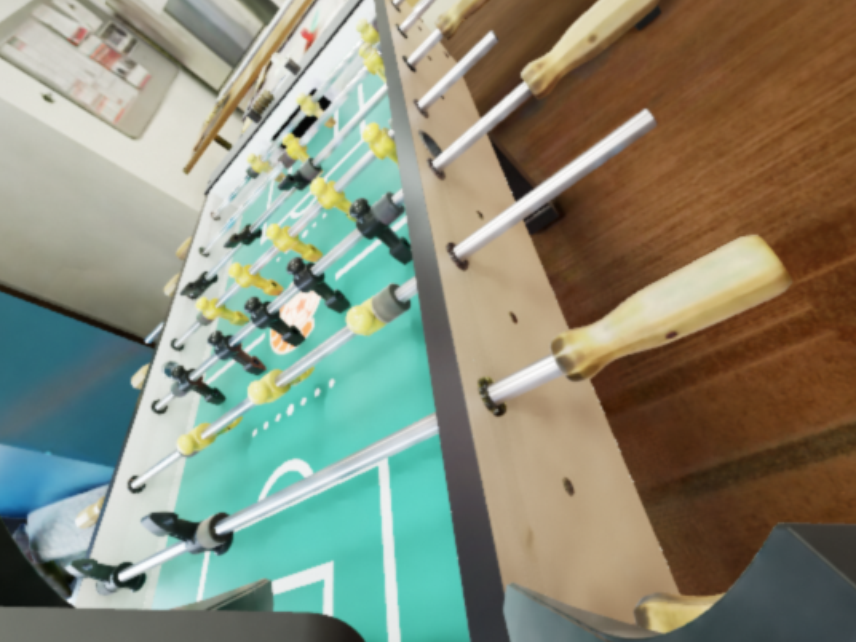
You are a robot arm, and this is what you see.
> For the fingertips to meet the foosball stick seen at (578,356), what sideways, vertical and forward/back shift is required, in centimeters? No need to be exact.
right: 11 centimeters, up: 2 centimeters, forward: 15 centimeters
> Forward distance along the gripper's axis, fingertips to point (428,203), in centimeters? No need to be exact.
35 centimeters
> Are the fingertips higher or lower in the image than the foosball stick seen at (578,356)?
lower
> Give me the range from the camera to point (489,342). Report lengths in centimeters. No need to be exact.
37 centimeters
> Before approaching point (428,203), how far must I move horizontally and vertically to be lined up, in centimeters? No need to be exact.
right: 3 centimeters, up: 9 centimeters
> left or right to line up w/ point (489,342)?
right
